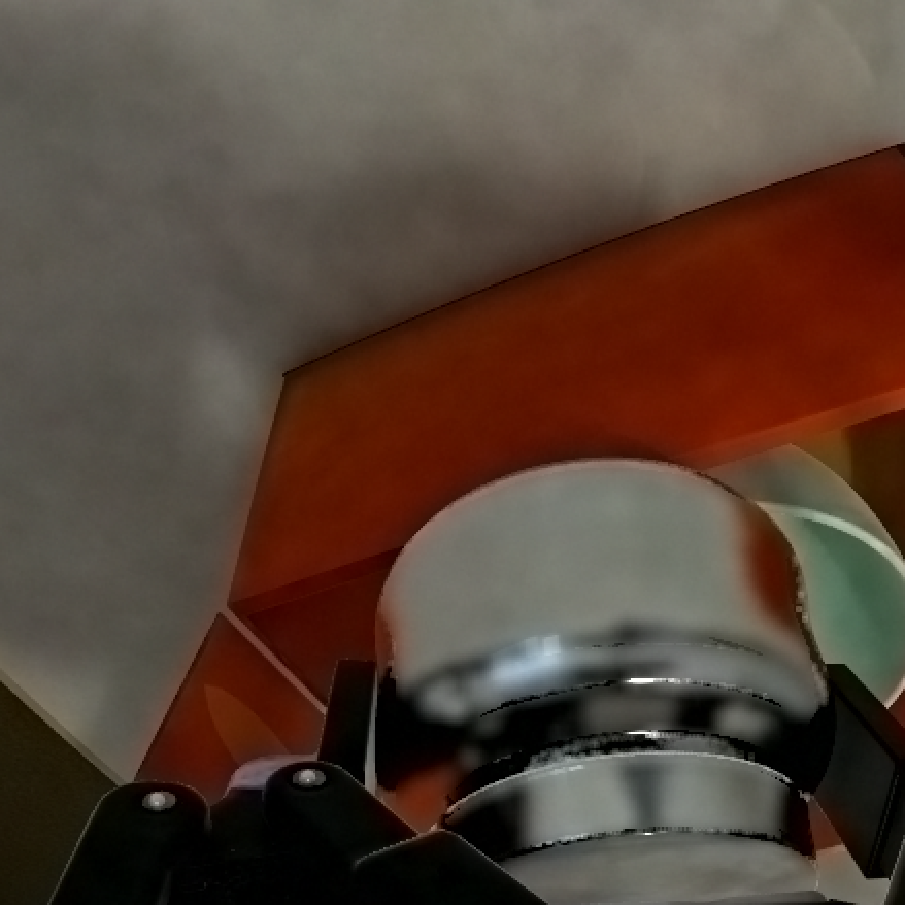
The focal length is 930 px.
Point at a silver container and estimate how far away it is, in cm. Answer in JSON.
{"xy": [640, 605], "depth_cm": 12.8}
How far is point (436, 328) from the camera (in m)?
0.26
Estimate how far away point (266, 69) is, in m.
0.21
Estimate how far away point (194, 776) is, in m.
0.21
